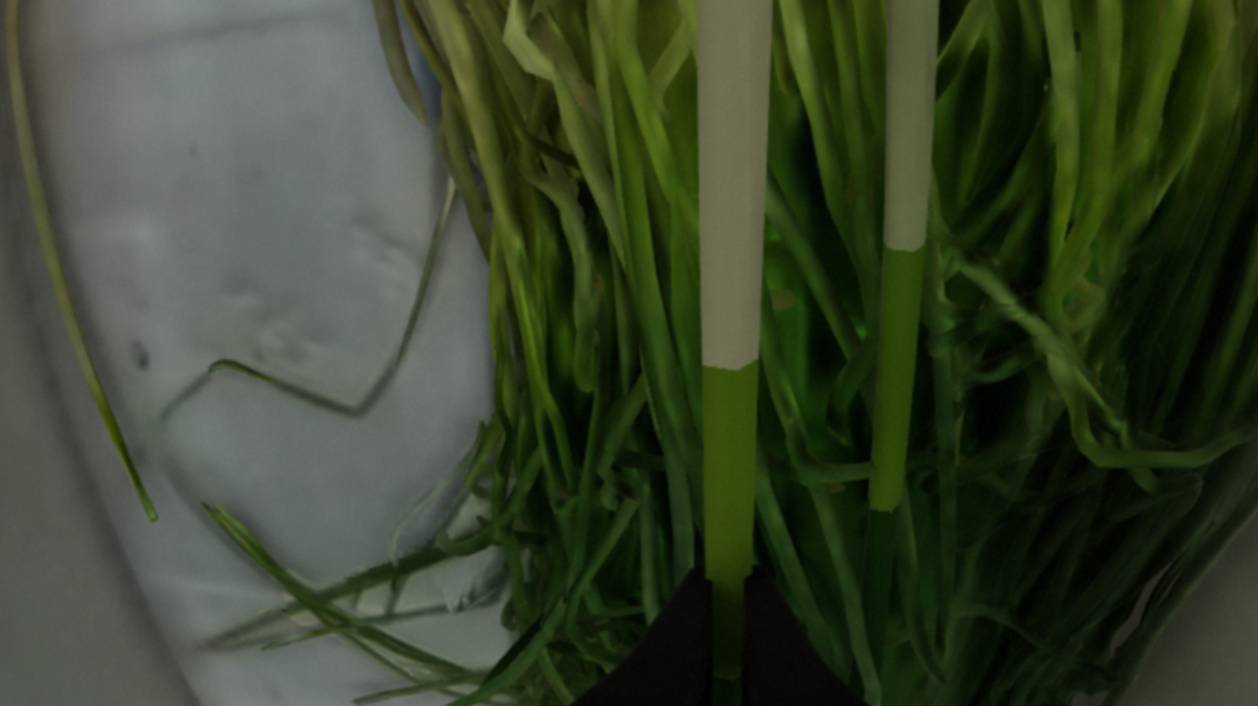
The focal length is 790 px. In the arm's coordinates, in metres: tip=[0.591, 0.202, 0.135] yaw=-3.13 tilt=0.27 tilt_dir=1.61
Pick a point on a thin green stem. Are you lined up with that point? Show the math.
Thin green stem: pixel (88, 375)
Where the gripper would land: (731, 424)
Error right in the picture ≈ -0.210 m
Error up in the picture ≈ -0.034 m, after correcting for the viewing angle (in raw pixels, the point is above the landing spot)
Picture right, in the arm's axes = (cos(yaw), sin(yaw)) = (cos(-3.13), sin(-3.13)) = (-1.000, -0.012)
Picture up, in the arm's axes = (-sin(yaw), cos(yaw)) = (0.012, -1.000)
Move = error right × picture right + error up × picture up = -0.210 × (-1.000, -0.012) + (-0.034) × (0.012, -1.000) = (0.210, 0.037) m
Goal = tip + move = (0.591, 0.202) + (0.210, 0.037) = (0.801, 0.239) m
Distance to move = √(0.210² + 0.037²) = 0.213 m
Lined up (within 0.02 m)? 0.213 ≥ 0.02, so no
